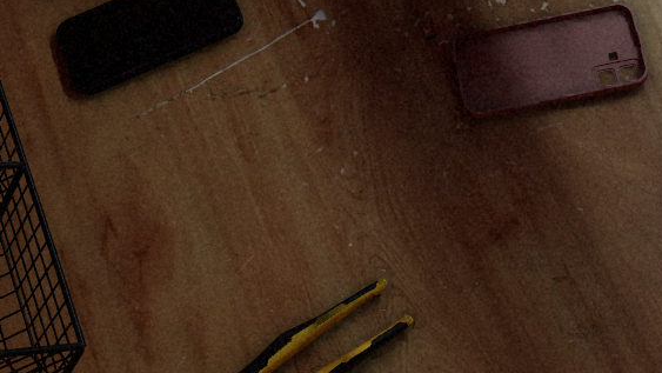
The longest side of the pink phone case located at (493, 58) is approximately fifteen centimetres.
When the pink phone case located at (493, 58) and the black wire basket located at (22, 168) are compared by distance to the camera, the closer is the black wire basket.
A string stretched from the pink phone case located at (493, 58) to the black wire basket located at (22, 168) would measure forty-seven centimetres.
